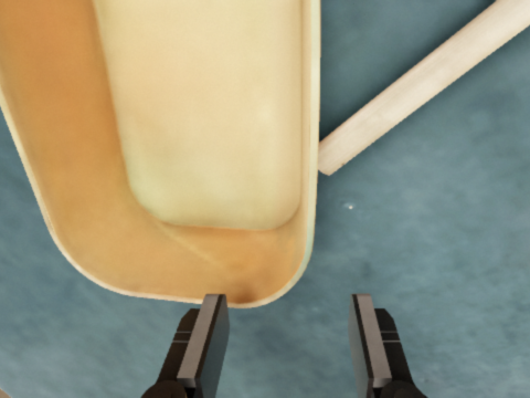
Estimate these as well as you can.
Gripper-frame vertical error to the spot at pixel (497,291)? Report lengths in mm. 39 down
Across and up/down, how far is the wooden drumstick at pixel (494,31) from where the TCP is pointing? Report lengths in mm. 77 right, then 94 up
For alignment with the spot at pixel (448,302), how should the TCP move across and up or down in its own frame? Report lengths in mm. 91 right, then 51 down
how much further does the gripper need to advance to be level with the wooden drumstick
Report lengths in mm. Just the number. 52
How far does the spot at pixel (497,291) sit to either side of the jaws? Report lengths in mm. 115 right
